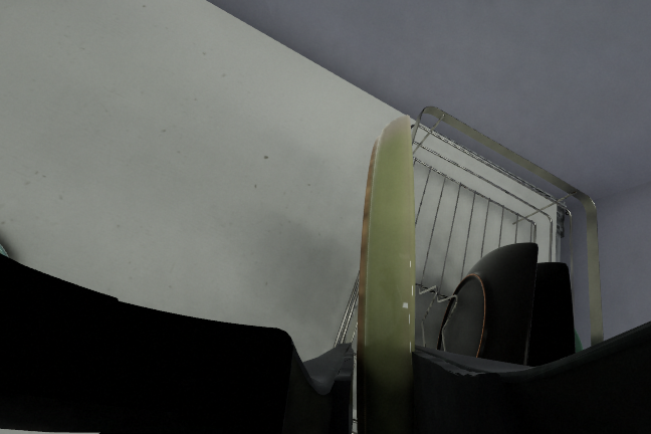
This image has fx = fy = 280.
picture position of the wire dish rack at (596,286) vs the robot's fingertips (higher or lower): higher
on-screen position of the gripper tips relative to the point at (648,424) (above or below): above
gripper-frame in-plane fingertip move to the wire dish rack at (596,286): right by 13 inches, down by 6 inches
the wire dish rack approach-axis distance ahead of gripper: 10 inches
